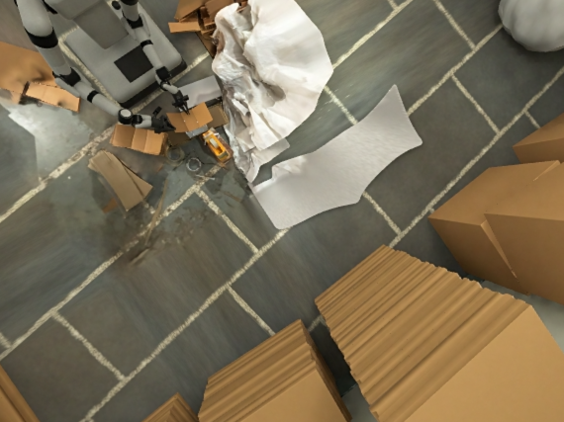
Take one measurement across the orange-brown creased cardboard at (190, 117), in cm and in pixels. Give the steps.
Physical span ≈ 23.1 cm
Edge pixels: (171, 124), (209, 112)
Span in the image = √((209 − 171)² + (124 − 112)²) = 40 px
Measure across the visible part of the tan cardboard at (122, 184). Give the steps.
Physical span ≈ 39.2 cm
Edge pixels: (99, 153), (136, 204)
Span in the image = √((136 − 99)² + (204 − 153)²) = 63 px
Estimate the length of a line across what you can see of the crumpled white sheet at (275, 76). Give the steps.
Physical span ≈ 73.8 cm
Edge pixels: (221, 94), (329, 59)
Span in the image = √((329 − 221)² + (94 − 59)²) = 114 px
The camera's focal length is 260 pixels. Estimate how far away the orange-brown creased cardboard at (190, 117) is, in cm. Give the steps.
Distance = focal length × physical span / span in the image = 260 × 23.1 / 40 = 150.2 cm
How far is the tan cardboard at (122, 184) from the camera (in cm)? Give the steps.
Distance = focal length × physical span / span in the image = 260 × 39.2 / 63 = 161.8 cm
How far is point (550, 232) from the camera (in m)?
1.199
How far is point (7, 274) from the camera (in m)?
1.612
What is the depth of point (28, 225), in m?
1.634
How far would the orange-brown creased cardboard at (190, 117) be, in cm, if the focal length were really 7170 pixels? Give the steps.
Distance = focal length × physical span / span in the image = 7170 × 23.1 / 40 = 4140.7 cm
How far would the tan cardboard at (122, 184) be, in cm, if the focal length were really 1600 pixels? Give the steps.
Distance = focal length × physical span / span in the image = 1600 × 39.2 / 63 = 995.6 cm
